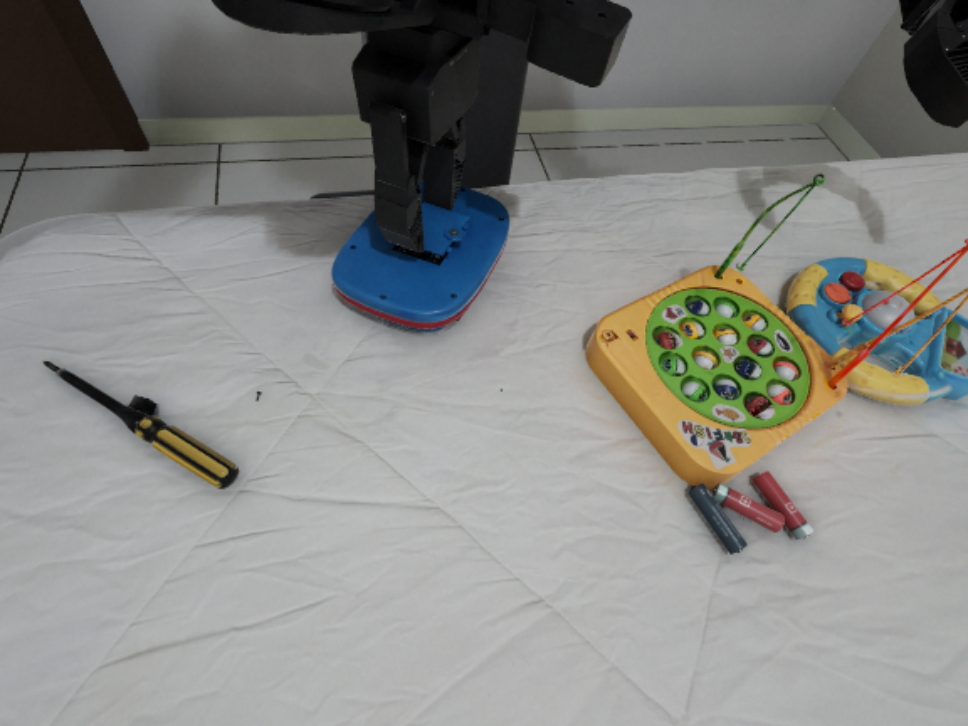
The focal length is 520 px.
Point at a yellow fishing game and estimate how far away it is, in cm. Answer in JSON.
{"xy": [728, 431], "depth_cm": 38.3}
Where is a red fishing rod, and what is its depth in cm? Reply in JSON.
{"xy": [837, 378], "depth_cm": 40.6}
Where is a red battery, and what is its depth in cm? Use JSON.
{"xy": [720, 491], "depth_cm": 37.4}
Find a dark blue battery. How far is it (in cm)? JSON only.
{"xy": [718, 516], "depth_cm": 36.3}
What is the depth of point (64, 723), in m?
0.277
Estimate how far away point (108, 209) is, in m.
1.317
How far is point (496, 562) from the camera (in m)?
0.345
